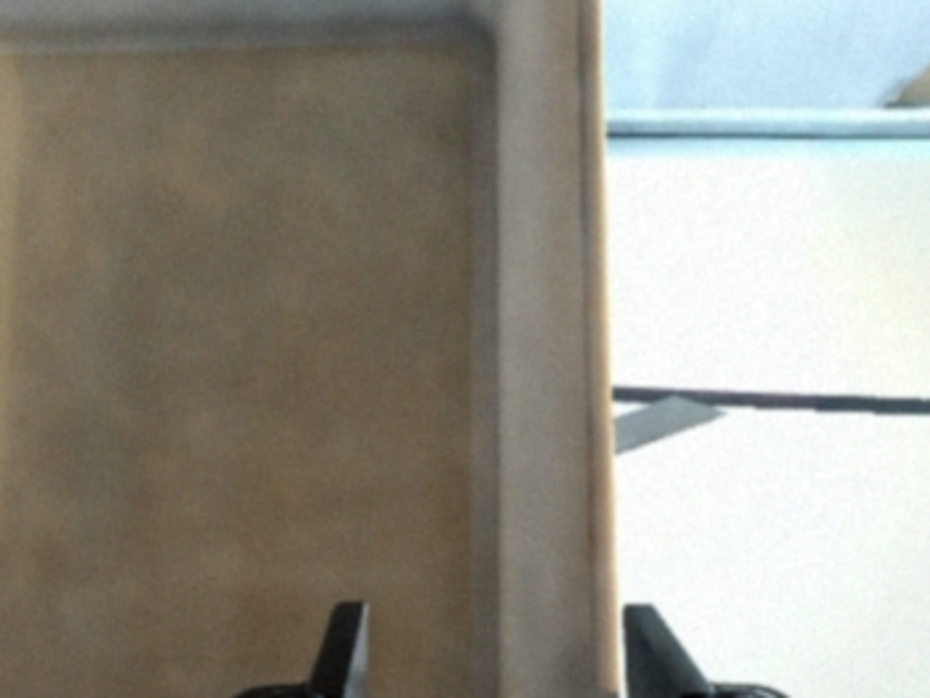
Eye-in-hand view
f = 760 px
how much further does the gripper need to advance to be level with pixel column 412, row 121 Pixel column 412, row 121: 12.2 centimetres.
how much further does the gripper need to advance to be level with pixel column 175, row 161 Pixel column 175, row 161: 12.8 centimetres.
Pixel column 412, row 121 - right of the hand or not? No
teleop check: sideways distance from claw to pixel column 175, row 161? Looks like 10.9 centimetres to the left.
